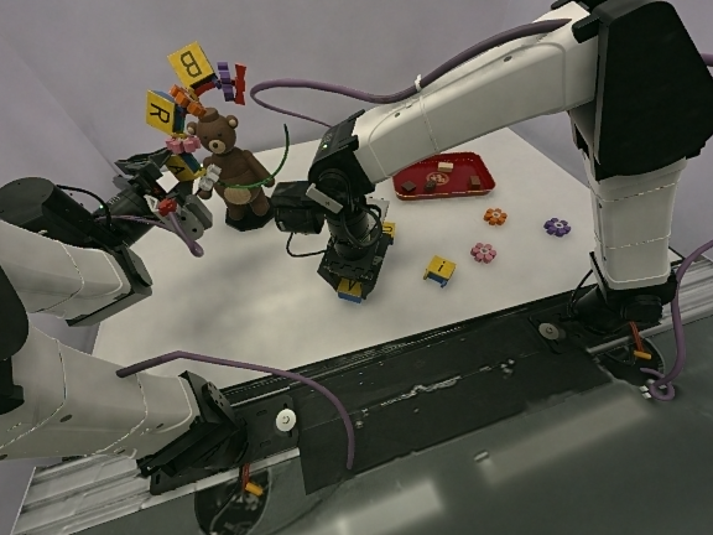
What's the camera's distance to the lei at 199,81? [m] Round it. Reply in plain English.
Relative to the camera, the lei at 199,81 sits at a depth of 0.35 metres.
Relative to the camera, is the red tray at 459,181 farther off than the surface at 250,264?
yep
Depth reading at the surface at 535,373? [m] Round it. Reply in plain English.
The estimated depth of the surface at 535,373 from the camera is 0.44 metres.
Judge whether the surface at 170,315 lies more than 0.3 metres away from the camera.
yep
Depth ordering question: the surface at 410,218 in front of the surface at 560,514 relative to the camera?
nope
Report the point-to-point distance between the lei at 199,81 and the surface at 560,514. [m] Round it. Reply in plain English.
A string stretched from the lei at 199,81 to the surface at 560,514 would measure 0.70 metres.
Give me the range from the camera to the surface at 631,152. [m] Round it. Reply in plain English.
The surface at 631,152 sits 0.22 metres from the camera.
